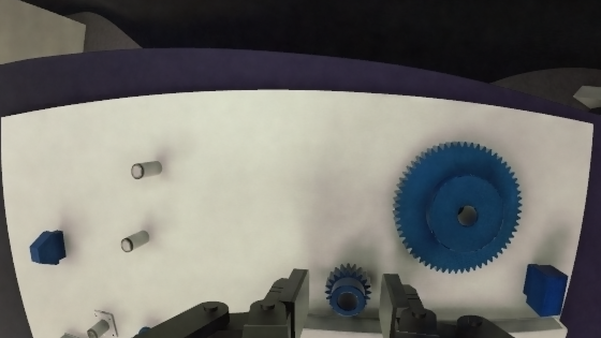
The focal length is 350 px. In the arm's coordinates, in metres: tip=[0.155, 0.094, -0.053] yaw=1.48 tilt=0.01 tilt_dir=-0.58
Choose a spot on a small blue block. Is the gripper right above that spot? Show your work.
Small blue block: pixel (50, 254)
Where the gripper would land: (345, 279)
Offset right in the picture: about -0.182 m
Offset up in the picture: about 0.002 m
Picture right, in the arm's axes = (cos(yaw), sin(yaw)) = (cos(1.48), sin(1.48)) = (0.091, 0.996)
Picture up, in the arm's axes = (-sin(yaw), cos(yaw)) = (-0.996, 0.091)
Move = offset right * picture right + offset up * picture up = -0.182 * (0.091, 0.996) + 0.002 * (-0.996, 0.091) = (-0.019, -0.181) m
Target = tip + move = (0.155, 0.094) + (-0.019, -0.181) = (0.136, -0.087) m
Length of the move = sqrt((-0.019)^2 + (-0.181)^2) = 0.182 m
Lined up (within 0.02 m)? 0.182 >= 0.02, so no
